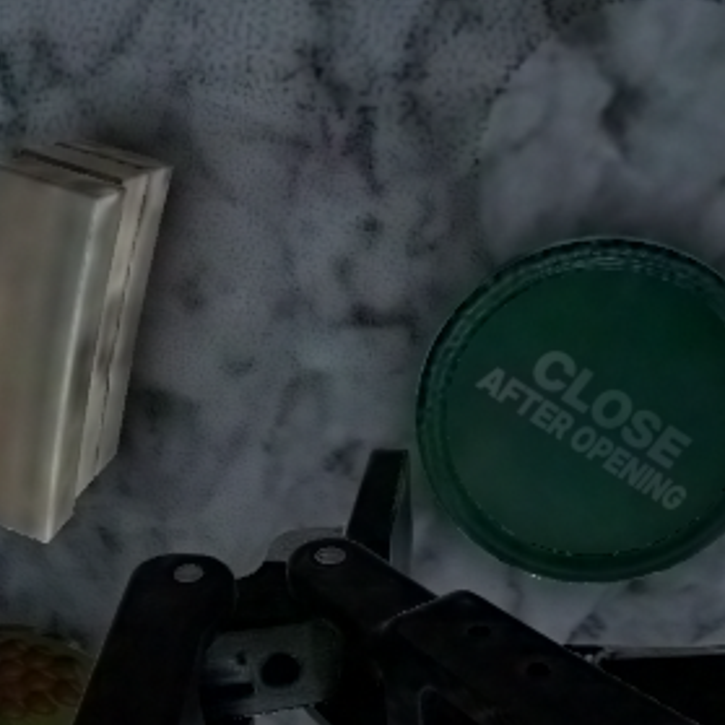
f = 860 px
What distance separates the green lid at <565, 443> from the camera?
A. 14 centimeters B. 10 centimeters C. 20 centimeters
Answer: C.
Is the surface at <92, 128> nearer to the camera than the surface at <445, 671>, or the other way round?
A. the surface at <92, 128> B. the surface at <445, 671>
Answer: B.
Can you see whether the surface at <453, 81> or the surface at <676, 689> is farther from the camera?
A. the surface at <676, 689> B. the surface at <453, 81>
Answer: B.
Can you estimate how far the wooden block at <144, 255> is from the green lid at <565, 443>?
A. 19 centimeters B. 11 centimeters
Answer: B.
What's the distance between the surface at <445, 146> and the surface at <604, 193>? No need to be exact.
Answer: 4 centimeters
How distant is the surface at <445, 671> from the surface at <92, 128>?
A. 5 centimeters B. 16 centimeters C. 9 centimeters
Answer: B.
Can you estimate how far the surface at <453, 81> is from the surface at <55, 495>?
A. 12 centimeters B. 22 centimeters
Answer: A.
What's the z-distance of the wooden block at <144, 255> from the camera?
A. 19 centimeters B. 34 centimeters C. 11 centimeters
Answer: A.
